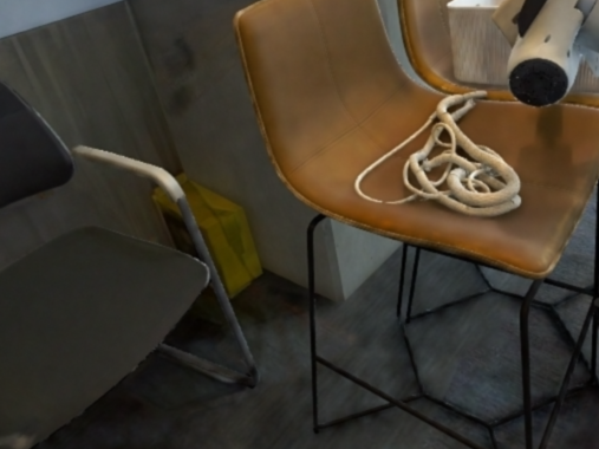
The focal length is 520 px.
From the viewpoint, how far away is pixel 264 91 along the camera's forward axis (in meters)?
0.766

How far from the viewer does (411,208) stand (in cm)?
74.4

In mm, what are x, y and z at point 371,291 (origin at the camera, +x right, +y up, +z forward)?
(230, -209, 1635)

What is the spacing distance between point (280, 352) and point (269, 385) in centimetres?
10.8

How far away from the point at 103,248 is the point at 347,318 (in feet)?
2.343

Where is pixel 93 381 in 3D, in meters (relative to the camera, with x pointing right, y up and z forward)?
(-0.358, -0.272, 0.969)

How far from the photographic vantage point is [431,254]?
5.618 feet

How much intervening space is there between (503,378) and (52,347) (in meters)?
1.031

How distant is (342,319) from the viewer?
5.145 feet

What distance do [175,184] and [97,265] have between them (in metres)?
0.277

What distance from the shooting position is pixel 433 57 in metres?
1.063

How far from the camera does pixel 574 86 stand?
90.9 centimetres

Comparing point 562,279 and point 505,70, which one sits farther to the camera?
point 562,279

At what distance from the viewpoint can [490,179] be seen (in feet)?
2.525

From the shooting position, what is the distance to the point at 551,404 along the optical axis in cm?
122.8

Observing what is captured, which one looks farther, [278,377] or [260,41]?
[278,377]

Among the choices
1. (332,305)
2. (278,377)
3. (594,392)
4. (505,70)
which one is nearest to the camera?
(505,70)
